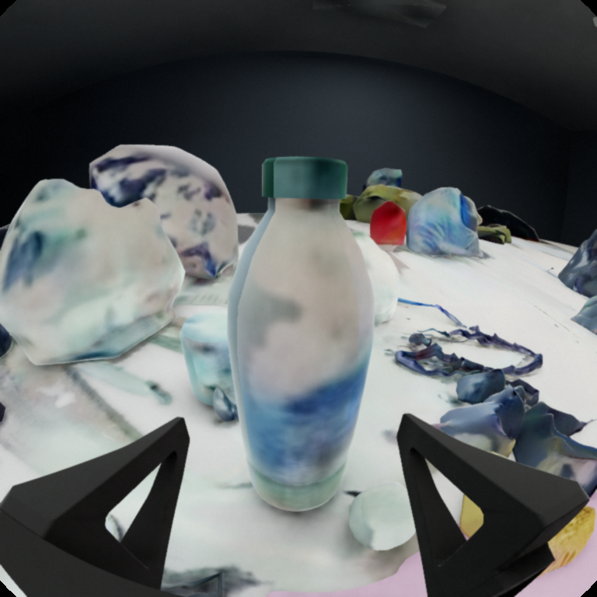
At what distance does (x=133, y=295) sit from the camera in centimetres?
31.1

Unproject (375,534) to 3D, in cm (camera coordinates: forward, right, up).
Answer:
(10.9, 4.0, -12.5)

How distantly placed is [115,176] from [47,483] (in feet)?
1.654

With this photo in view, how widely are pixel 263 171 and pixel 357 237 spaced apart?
0.735 feet

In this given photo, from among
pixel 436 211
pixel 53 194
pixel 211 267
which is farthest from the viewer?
pixel 436 211

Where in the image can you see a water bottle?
[286,310]

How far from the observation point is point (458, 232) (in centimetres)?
80.3

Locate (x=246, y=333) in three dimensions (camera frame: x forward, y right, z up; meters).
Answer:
(0.105, -0.019, -0.013)

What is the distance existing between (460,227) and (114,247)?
3.029 ft

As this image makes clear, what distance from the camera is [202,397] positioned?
0.802 ft

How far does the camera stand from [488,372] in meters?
0.255

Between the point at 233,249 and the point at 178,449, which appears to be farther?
the point at 233,249

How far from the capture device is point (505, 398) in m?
0.195

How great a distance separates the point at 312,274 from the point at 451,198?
0.924m

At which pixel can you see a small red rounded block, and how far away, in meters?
(385,227), 0.811 meters

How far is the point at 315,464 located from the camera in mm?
128

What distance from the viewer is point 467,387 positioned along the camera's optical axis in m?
0.251

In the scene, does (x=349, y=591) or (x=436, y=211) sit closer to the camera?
(x=349, y=591)

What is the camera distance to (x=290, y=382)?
4.10 inches
